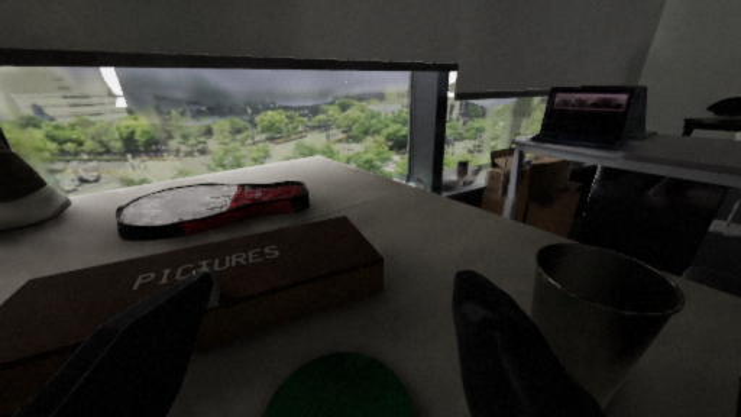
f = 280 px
Along the gripper's pointing direction, point <701, 365> lies ahead of the fingertips by 33 millimetres.
Point <388, 194> lies roughly 411 millimetres from the fingertips.
Relative to the gripper, point <701, 365> is on the right.
